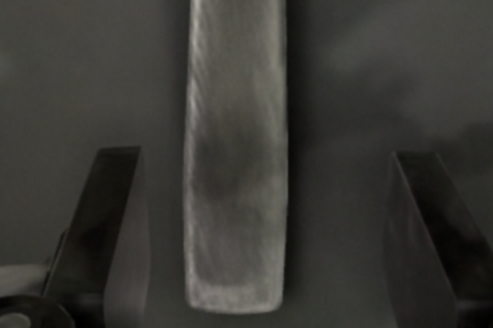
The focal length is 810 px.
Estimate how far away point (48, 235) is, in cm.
14.7
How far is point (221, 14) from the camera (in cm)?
11.8
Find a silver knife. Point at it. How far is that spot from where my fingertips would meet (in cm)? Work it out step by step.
Where the fingertips would meet: at (264, 199), depth ≈ 12.2 cm
Silver knife: at (223, 52), depth ≈ 12.1 cm
Forward = object depth - fingertip depth = 12.1 - 12.2 = -0.1 cm
Right of the fingertips ≈ -0.6 cm
Down from the fingertips ≈ -2.2 cm
Distance = √(forward² + right² + down²) = √((-0.1)² + (-0.6)² + (-2.2)²) = 2.3 cm
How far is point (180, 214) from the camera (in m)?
0.144
